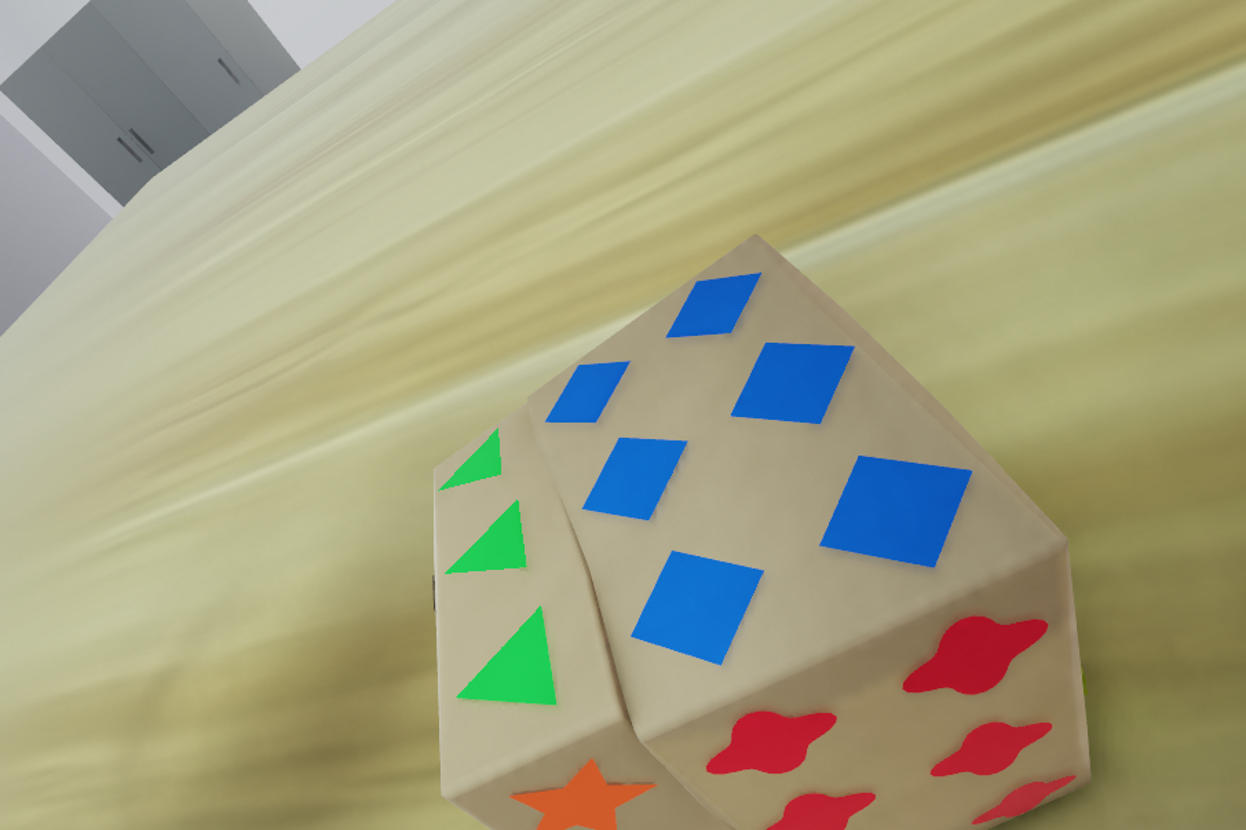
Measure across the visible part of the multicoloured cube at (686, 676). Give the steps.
True size ~ 5.4 cm
Endpoints: (482, 824), (992, 457)
Size in pixels = sqrt((992 - 482)**2 + (824 - 457)**2) = 628 px
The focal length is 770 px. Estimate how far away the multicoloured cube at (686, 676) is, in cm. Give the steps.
Depth = focal length * true size / size in pixels = 770 * 5.4 / 628 = 6.6 cm
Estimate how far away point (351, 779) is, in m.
0.156
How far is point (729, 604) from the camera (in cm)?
6.5
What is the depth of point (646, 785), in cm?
6.9
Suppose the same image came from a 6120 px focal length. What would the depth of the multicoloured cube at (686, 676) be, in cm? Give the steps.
Depth = focal length * true size / size in pixels = 6120 * 5.4 / 628 = 52.6 cm
